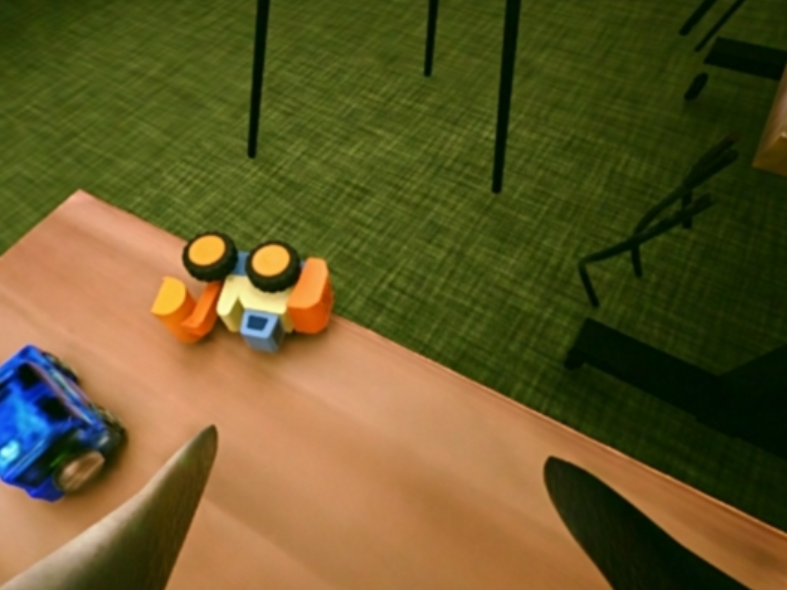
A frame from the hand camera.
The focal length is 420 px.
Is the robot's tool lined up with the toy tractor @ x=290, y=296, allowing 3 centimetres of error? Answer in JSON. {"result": false}
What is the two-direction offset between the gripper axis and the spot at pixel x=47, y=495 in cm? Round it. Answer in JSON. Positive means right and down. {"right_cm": -17, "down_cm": 6}
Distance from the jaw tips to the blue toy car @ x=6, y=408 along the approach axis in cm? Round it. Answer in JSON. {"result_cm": 10}
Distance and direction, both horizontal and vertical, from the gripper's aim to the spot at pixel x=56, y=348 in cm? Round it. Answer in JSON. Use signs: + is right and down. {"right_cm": -21, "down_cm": 0}
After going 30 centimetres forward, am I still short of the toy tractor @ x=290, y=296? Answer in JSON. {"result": false}
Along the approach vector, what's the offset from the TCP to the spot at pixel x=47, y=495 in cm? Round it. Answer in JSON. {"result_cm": 10}
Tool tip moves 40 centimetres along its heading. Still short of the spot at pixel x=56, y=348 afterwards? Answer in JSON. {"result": false}
